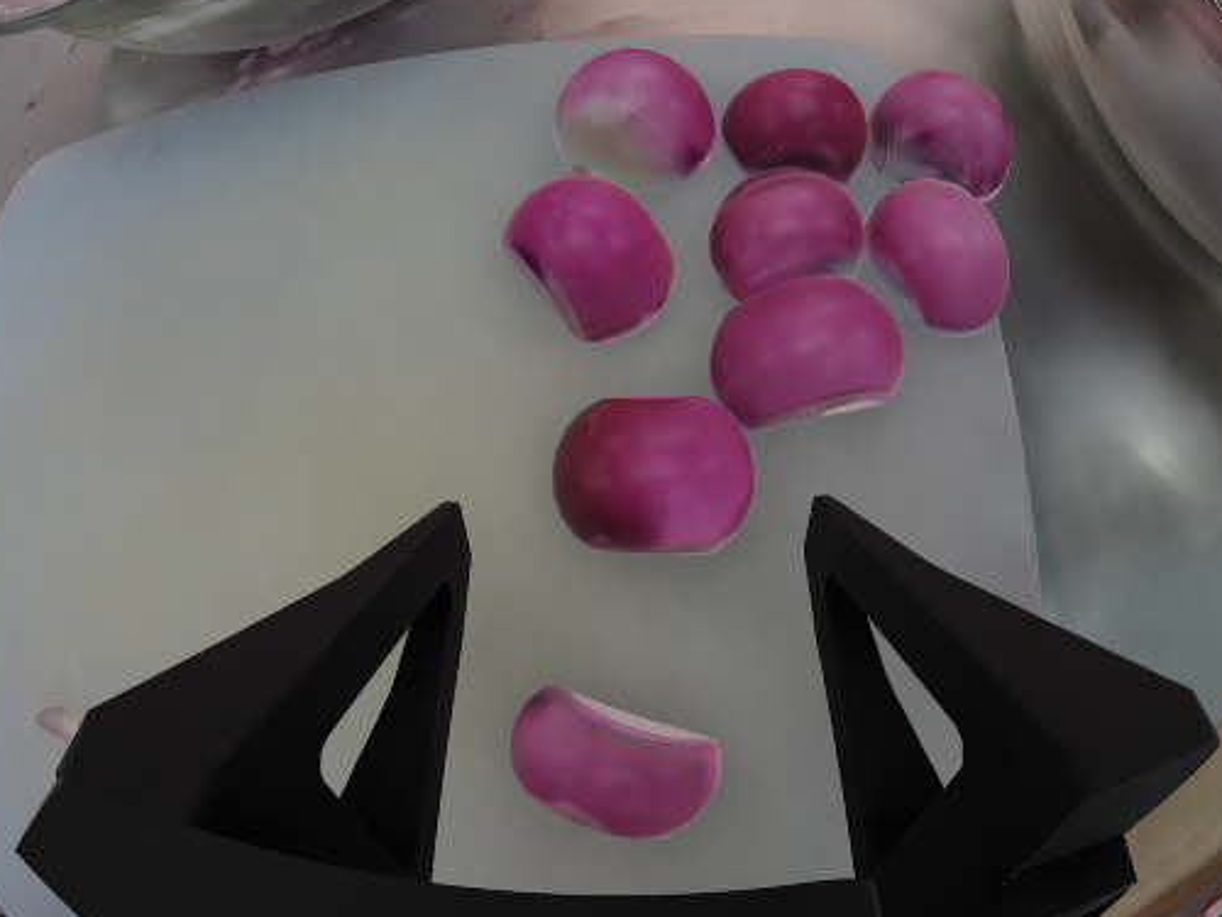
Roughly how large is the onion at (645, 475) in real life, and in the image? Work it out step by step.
True size ~ 4.8 cm
Edge pixels: (552, 475), (757, 475)
Size in pixels = 757 - 552 = 205 px
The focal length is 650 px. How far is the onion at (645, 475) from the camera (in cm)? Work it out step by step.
Depth = focal length * true size / size in pixels = 650 * 4.8 / 205 = 15.2 cm
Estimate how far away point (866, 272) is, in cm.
17.5
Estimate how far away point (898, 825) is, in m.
0.076
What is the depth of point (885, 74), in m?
0.197
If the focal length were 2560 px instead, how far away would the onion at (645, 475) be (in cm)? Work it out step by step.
Depth = focal length * true size / size in pixels = 2560 * 4.8 / 205 = 59.9 cm
